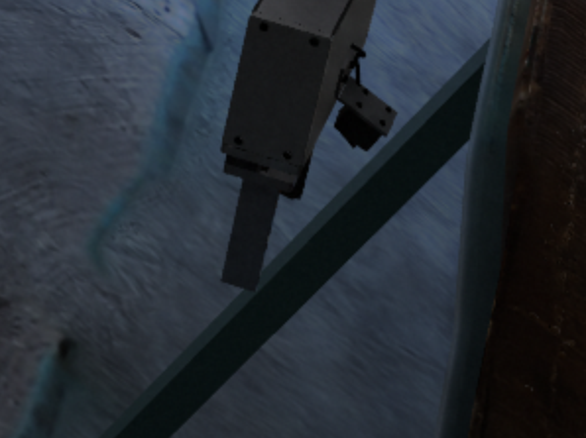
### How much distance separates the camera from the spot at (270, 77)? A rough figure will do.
4 feet.

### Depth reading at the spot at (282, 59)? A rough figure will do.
4 feet.

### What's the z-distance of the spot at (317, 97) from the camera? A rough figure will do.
4 feet.

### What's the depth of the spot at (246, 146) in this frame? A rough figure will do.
4 feet.

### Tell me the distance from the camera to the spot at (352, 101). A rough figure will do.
4 feet.

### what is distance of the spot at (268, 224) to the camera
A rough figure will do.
4 feet.

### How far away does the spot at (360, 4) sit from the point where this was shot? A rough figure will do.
4 feet.

